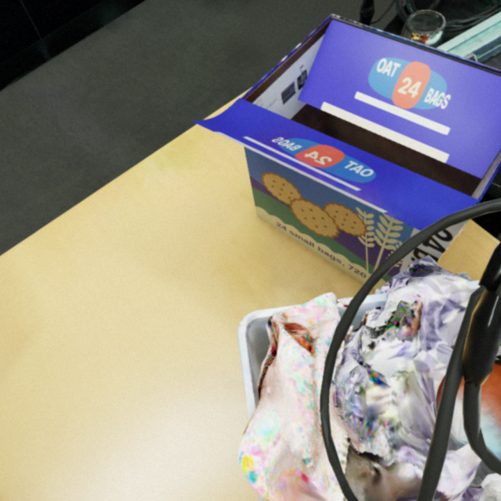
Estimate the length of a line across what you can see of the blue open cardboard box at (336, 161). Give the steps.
Real span ≈ 30.6 cm
Edges: (261, 219), (469, 59)
Span in the image = sqrt((469 - 261)^2 + (219 - 59)^2) = 262 px
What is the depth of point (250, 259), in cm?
71.4
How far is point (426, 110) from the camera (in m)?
0.538
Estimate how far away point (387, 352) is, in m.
0.444
